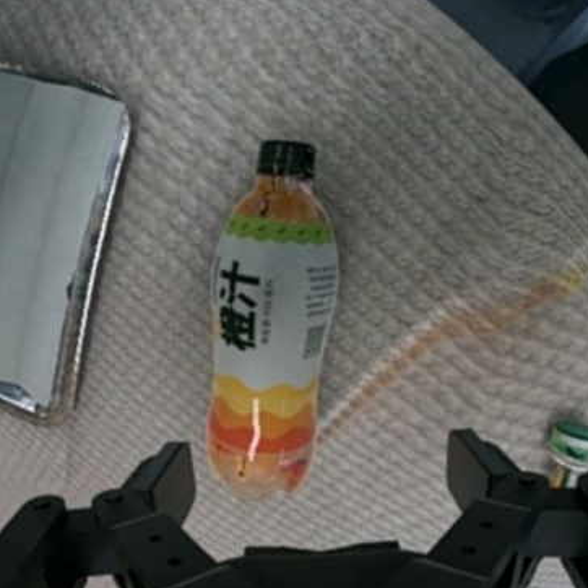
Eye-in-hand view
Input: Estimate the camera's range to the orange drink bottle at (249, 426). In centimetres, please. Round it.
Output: approx. 24 cm
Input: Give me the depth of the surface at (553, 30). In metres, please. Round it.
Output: approx. 0.35 m
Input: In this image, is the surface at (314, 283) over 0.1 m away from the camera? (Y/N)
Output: Y
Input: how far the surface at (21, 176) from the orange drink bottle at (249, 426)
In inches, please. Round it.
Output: approx. 8 in
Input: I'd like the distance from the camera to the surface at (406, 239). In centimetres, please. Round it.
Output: approx. 27 cm
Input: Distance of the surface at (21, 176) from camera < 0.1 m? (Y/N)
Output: N
